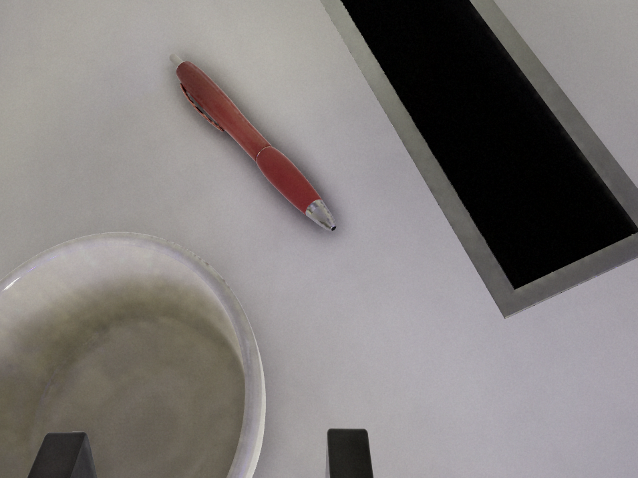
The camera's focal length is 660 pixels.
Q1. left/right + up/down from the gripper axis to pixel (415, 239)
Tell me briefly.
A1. Shift 6.7 cm to the right and 3.3 cm down.

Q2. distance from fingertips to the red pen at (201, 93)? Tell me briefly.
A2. Approximately 23.5 cm.

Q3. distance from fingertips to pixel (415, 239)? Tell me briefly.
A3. Approximately 17.4 cm.

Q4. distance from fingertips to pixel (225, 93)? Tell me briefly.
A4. Approximately 24.6 cm.

